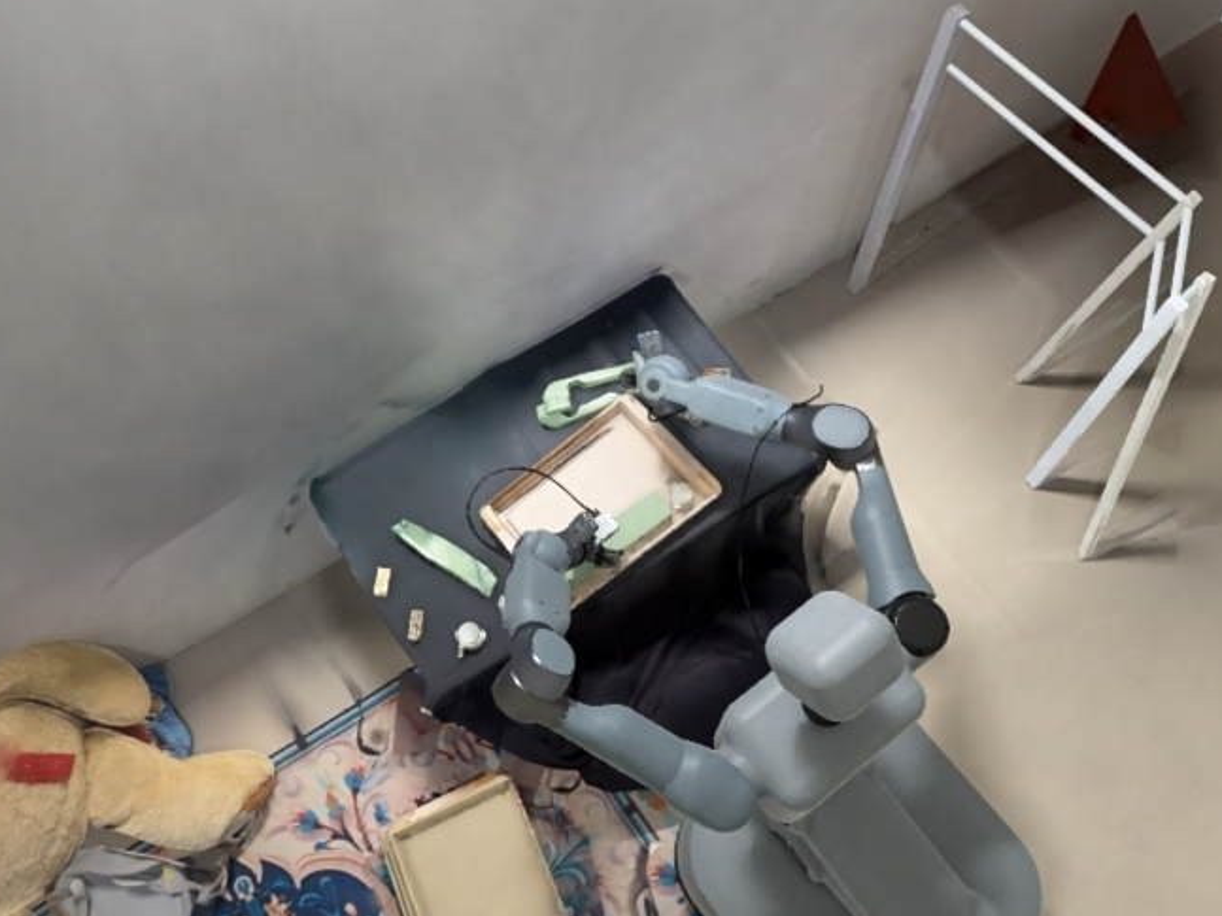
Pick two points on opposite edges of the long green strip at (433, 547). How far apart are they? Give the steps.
Real size: about 23.4 cm
Opposite edges: (398, 524), (494, 586)
Size in pixels = sqrt((494 - 398)^2 + (586 - 524)^2) = 114 px
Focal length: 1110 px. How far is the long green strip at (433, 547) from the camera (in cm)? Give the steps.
Depth = focal length * real size / size in pixels = 1110 * 23.4 / 114 = 227.8 cm
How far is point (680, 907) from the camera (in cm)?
235.8
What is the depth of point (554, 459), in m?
2.31
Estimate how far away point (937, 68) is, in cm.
231.5
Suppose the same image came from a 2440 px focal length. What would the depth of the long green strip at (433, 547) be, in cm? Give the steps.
Depth = focal length * real size / size in pixels = 2440 * 23.4 / 114 = 500.8 cm
